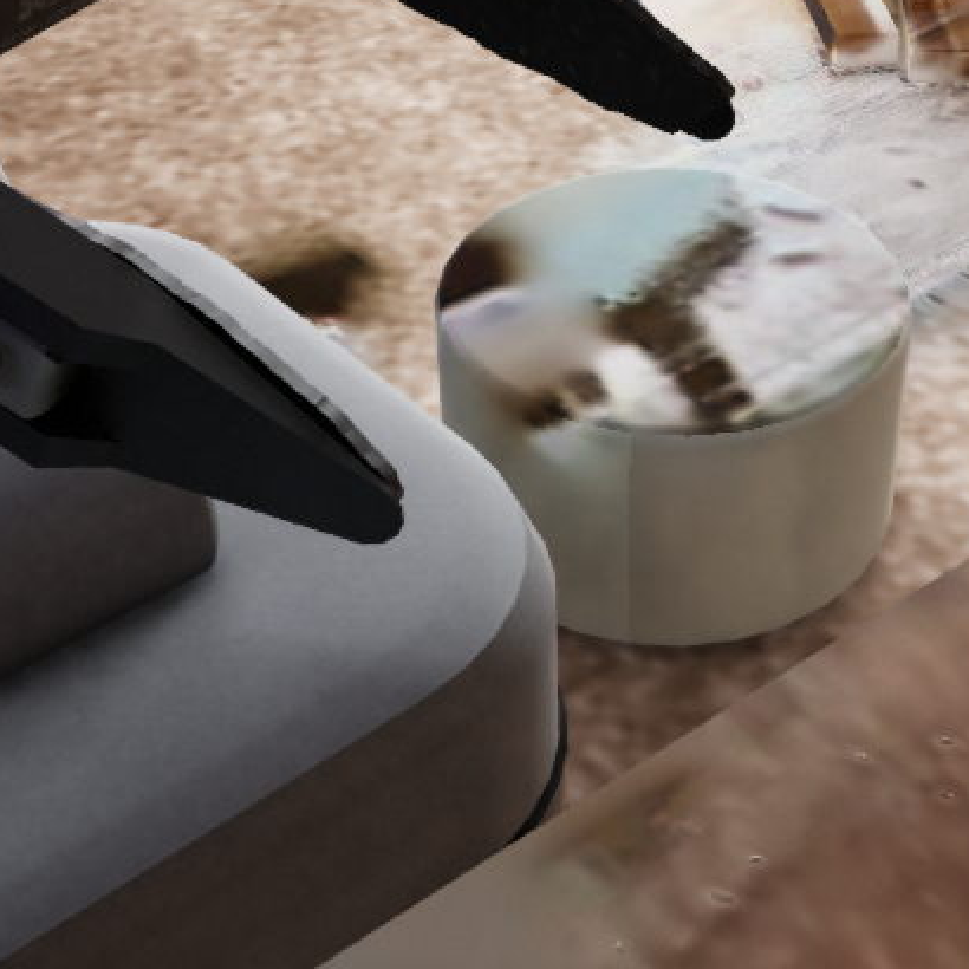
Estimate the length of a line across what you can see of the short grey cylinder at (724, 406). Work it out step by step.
Physical span ~ 33.0 cm
Endpoints: (440, 406), (902, 406)
Span in the image = 902 - 440 = 462 px
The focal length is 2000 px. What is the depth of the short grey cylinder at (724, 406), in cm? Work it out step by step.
Distance from the camera = focal length * physical span / span in the image = 2000 * 33.0 / 462 = 142.9 cm
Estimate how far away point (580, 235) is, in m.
1.519
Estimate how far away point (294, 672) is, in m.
1.054
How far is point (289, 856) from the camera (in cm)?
102.4
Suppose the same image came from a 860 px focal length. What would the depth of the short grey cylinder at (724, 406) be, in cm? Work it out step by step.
Distance from the camera = focal length * physical span / span in the image = 860 * 33.0 / 462 = 61.4 cm
